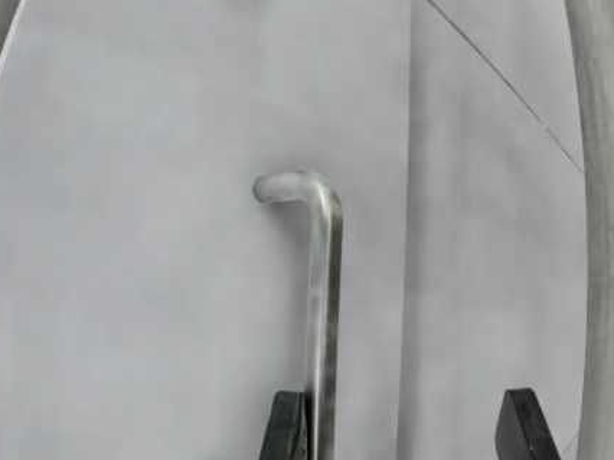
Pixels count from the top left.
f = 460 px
Measure the gap from the fingertips to the spot at pixel x=407, y=118. I need it in centimetres.
=> 12.7 cm
How far should I advance the hand so its fingertips are level with the spot at pixel x=244, y=312? I need it in centimetres.
=> 1.8 cm
Please state the horizontal and vertical adjustment that aligns the gripper's axis with the spot at pixel x=244, y=312. I need it in centimetres.
=> 4.4 cm to the left and 1.8 cm up
